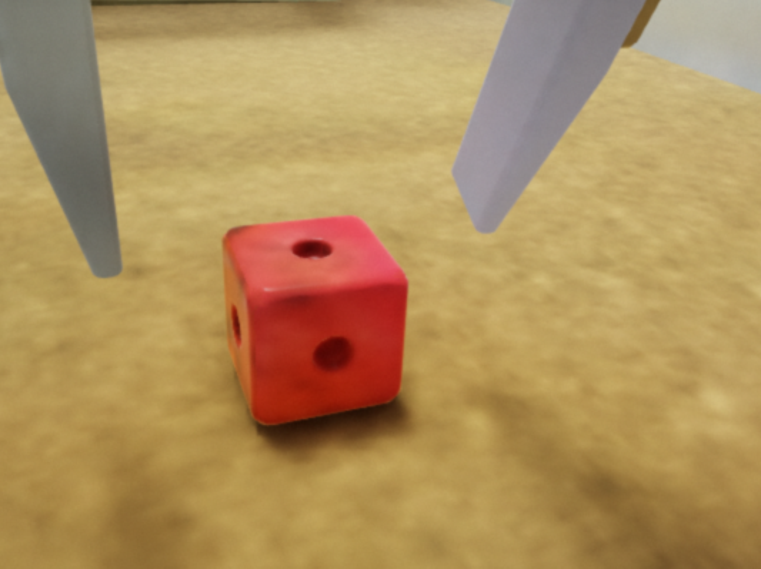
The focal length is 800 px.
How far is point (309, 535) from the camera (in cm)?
14.7
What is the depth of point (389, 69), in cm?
44.2
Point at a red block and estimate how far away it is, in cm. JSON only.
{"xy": [283, 300], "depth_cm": 15.7}
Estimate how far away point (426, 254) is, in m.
0.250
